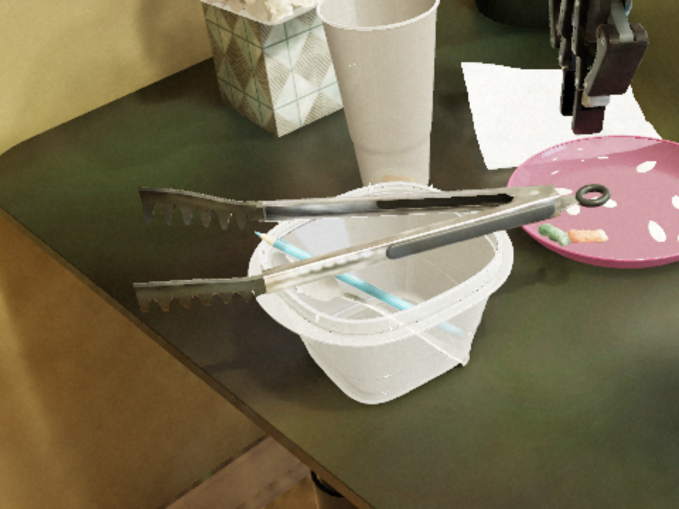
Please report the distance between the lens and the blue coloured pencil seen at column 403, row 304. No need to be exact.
73 cm

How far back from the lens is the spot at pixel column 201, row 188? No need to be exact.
96 cm

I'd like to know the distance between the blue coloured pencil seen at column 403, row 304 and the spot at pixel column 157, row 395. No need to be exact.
69 cm

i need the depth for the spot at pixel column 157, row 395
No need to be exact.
134 cm

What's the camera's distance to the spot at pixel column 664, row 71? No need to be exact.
104 cm

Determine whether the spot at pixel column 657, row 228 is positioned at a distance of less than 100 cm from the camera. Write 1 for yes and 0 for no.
1

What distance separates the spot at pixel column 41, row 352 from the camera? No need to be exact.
120 cm

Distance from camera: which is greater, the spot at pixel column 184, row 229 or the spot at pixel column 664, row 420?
the spot at pixel column 184, row 229

